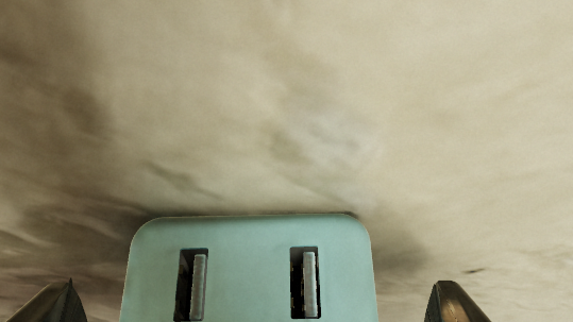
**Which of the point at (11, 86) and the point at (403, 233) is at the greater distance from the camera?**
The point at (403, 233).

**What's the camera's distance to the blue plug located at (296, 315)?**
9.0 cm.

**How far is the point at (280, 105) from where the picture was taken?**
6.8 cm.

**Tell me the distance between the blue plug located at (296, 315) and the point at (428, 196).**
3.0 cm.

